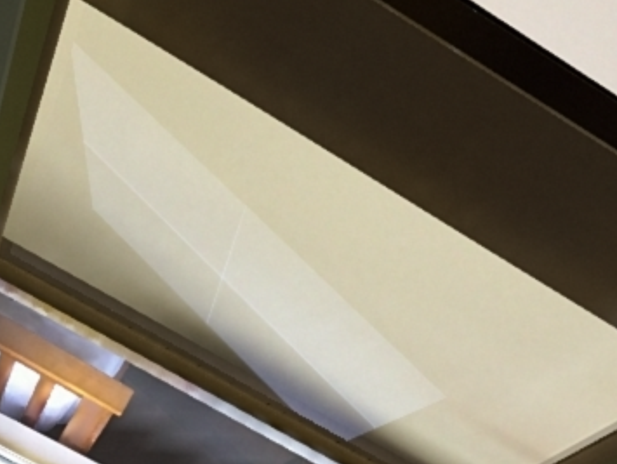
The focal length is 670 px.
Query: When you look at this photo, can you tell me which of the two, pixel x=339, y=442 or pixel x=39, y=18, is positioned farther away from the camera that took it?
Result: pixel x=339, y=442
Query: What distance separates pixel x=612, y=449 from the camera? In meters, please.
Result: 0.859 m
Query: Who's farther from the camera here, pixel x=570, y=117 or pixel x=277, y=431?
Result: pixel x=277, y=431
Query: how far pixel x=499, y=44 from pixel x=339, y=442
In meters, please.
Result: 0.668 m
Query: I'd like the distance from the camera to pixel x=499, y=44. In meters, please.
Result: 0.574 m
